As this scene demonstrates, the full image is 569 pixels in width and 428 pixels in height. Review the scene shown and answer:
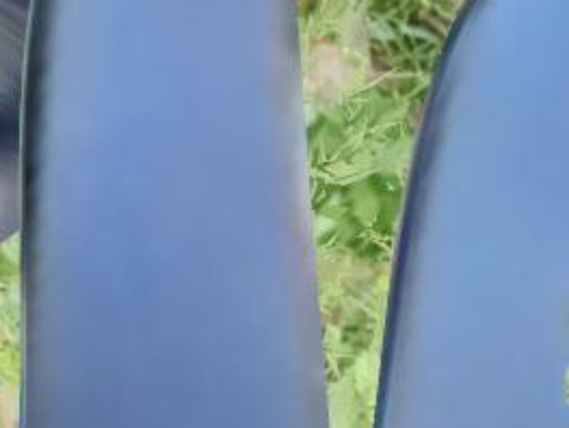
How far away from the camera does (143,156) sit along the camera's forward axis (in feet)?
0.344

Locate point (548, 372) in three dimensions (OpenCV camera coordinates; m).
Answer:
(0.023, 0.014, 0.117)

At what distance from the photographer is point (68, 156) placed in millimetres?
103

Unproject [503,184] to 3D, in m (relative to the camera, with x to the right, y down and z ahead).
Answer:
(0.019, -0.002, 0.115)

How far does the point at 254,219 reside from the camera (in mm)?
108

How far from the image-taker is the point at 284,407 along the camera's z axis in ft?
0.359

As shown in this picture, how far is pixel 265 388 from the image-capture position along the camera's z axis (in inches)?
4.29

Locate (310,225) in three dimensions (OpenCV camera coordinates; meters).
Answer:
(0.002, 0.001, 0.110)

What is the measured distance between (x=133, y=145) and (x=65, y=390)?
0.020 m

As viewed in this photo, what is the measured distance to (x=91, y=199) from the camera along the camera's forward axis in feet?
0.340

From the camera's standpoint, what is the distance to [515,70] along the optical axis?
0.378 ft

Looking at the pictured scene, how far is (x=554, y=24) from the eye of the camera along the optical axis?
0.382ft

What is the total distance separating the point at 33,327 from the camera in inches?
4.03
